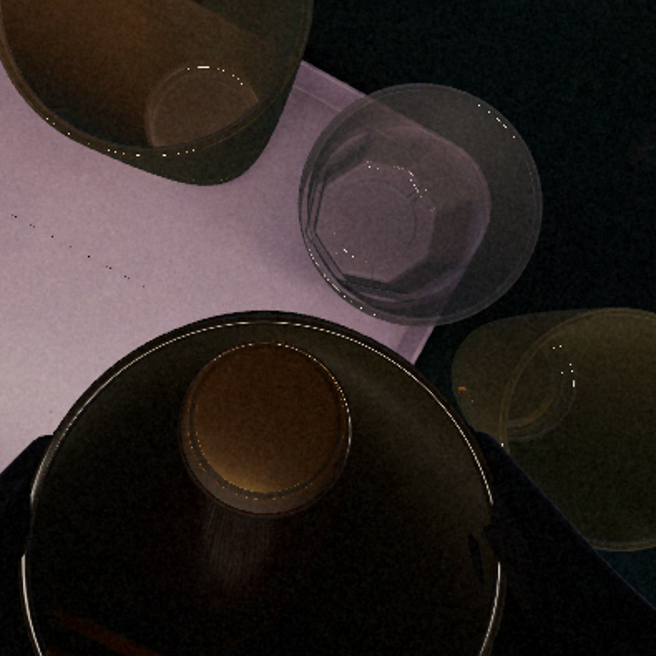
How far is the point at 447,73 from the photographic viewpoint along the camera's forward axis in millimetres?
279

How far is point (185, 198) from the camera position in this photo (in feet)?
0.88

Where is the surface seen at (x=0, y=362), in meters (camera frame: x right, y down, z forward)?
(-0.165, 0.017, 0.268)

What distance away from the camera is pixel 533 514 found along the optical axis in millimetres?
83

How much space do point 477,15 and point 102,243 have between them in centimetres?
22.4

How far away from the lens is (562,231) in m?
0.29

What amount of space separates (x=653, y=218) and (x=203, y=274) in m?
0.23

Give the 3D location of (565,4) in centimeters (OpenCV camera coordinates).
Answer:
(12.1, -16.7, 28.1)

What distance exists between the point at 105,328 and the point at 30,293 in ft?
0.14

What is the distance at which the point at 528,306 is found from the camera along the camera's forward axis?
0.30 meters

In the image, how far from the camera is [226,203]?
0.27 m

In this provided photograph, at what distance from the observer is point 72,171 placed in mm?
260

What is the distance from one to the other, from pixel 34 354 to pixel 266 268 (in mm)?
125

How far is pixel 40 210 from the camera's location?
0.26 m
